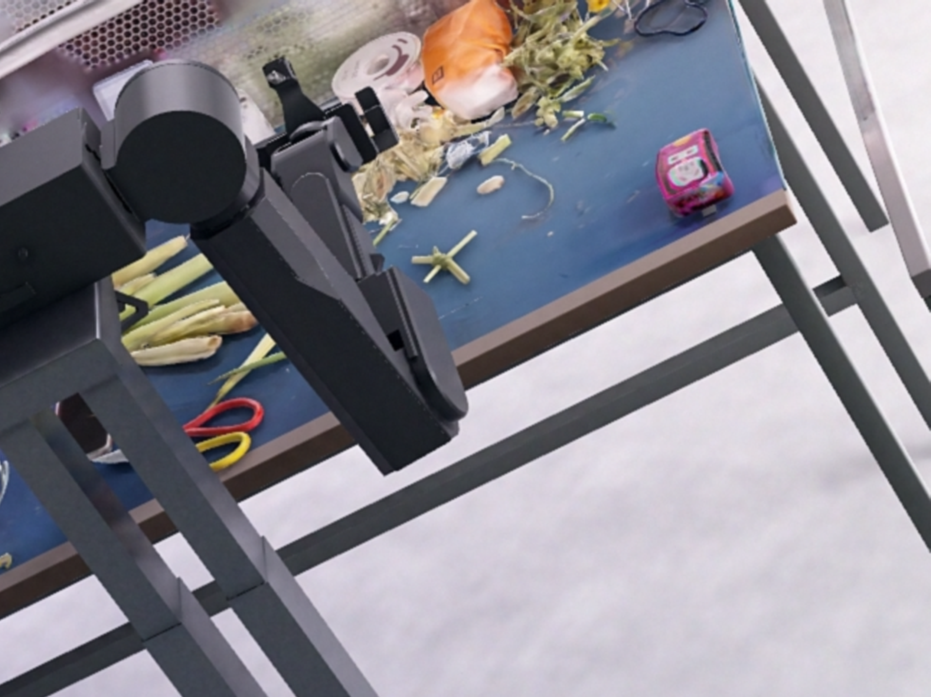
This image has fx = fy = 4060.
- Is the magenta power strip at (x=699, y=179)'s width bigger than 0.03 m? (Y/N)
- Y.
